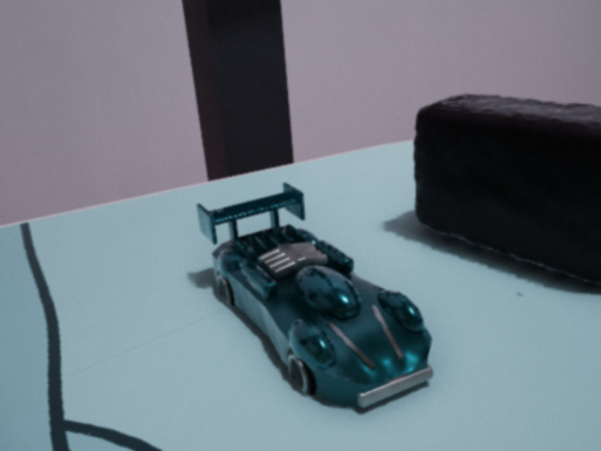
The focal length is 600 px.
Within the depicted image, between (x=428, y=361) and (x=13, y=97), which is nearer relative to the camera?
(x=428, y=361)

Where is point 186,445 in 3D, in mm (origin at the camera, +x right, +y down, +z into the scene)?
(-21, 41, 109)

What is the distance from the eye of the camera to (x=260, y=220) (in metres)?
0.206

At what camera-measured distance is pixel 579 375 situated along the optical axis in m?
0.120

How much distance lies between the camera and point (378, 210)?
0.207 metres

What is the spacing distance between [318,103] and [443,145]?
0.660 m

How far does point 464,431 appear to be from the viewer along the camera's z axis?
0.108 meters

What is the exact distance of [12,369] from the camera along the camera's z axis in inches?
5.30

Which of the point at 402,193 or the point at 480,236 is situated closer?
the point at 480,236

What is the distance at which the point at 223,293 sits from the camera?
15.9 centimetres

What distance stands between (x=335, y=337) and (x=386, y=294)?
0.017 metres

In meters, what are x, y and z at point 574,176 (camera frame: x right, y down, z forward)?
(0.064, -0.012, 0.142)

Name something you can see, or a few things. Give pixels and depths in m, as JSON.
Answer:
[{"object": "dark glossy block", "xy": [540, 158], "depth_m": 0.147}]

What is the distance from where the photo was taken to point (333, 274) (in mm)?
132

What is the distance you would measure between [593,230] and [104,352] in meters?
0.119

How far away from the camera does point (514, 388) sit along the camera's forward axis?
0.117m

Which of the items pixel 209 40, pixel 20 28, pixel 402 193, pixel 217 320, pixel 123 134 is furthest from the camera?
pixel 123 134

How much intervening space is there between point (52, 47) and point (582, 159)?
630 mm
